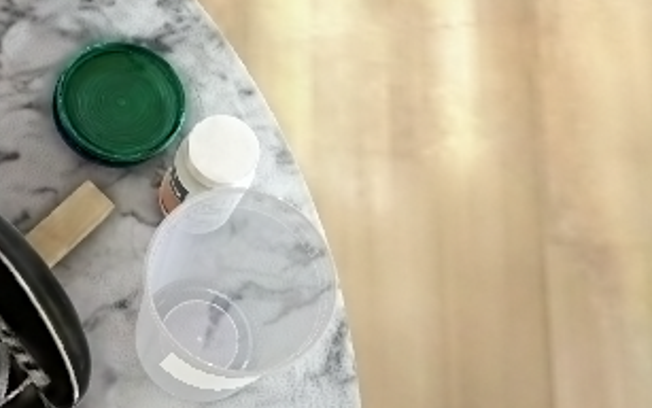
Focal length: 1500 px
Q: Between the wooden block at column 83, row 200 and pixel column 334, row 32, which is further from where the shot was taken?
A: Pixel column 334, row 32 sits farther back.
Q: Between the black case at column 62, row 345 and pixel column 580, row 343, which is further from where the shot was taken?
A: Pixel column 580, row 343 sits farther back.
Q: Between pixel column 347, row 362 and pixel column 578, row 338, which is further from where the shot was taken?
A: Pixel column 578, row 338 sits farther back.
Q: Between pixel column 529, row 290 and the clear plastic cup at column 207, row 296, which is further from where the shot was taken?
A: Pixel column 529, row 290 sits farther back.
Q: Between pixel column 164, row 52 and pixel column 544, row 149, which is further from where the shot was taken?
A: Pixel column 544, row 149 sits farther back.
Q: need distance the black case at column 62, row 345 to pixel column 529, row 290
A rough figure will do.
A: It comes to 1.1 m.
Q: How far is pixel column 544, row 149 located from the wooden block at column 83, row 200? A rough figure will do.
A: I'd say 1.1 m.
